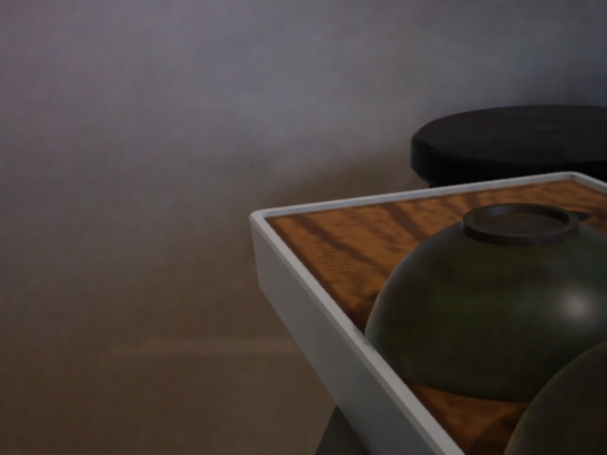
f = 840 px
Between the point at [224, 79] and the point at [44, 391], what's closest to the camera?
point at [224, 79]
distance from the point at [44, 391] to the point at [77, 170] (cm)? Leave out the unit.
23
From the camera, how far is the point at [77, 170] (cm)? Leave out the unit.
72
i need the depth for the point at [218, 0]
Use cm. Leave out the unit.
64
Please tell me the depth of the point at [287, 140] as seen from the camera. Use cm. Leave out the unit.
66
